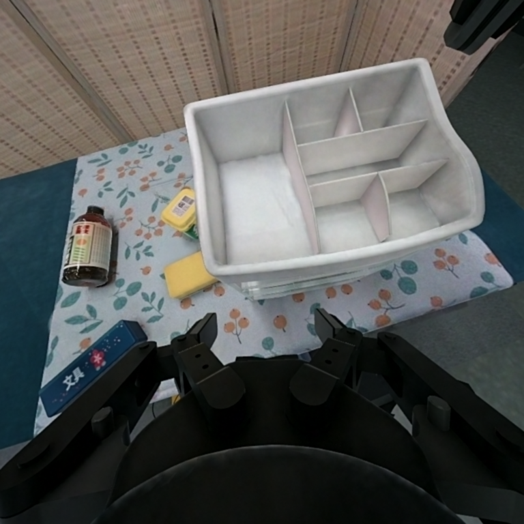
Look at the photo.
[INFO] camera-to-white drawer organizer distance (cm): 13
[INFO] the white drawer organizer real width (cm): 22
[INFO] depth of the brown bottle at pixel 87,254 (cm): 33
